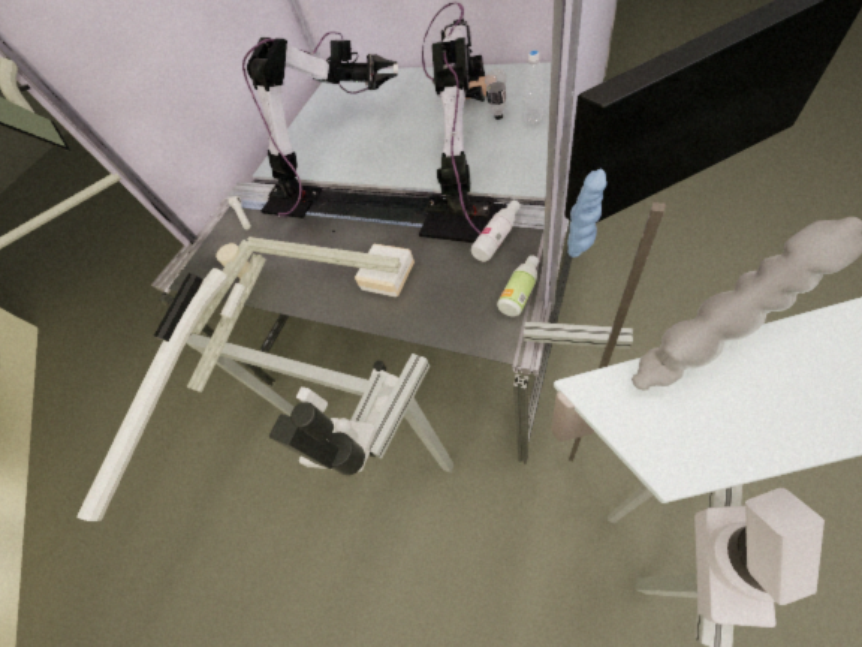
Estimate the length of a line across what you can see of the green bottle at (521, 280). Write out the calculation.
Actual size: about 17.0 cm
Opposite edges: (505, 314), (534, 256)
Size in the image = sqrt((534 - 505)^2 + (314 - 256)^2) = 65 px
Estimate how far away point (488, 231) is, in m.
1.106
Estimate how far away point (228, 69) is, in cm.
148.2
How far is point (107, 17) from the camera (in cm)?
112.0
